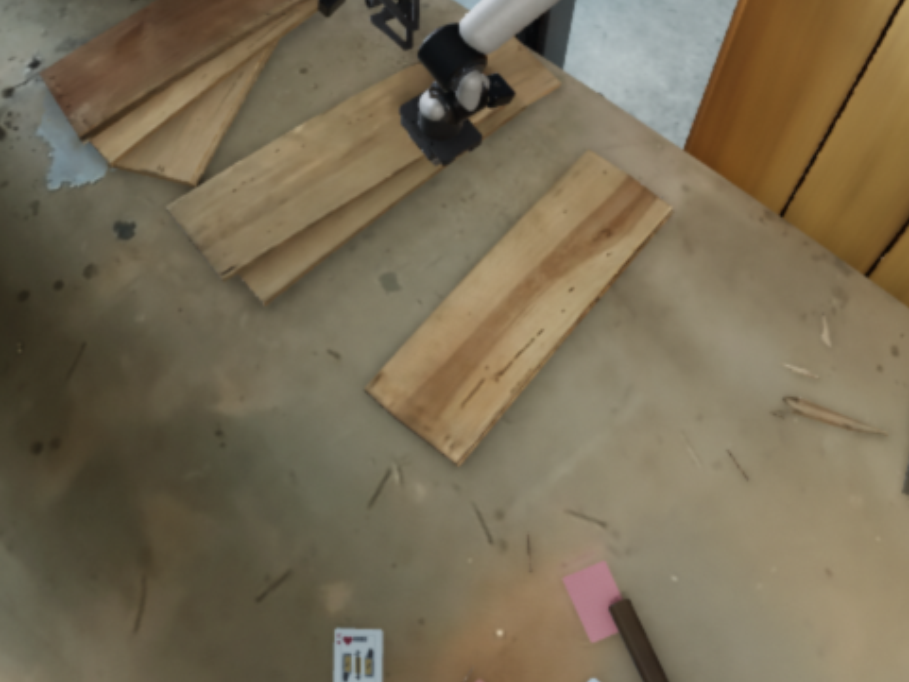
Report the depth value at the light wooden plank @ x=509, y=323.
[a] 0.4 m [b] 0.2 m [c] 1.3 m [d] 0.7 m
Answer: [c] 1.3 m
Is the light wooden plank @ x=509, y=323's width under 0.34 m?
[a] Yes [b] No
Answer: [a] Yes
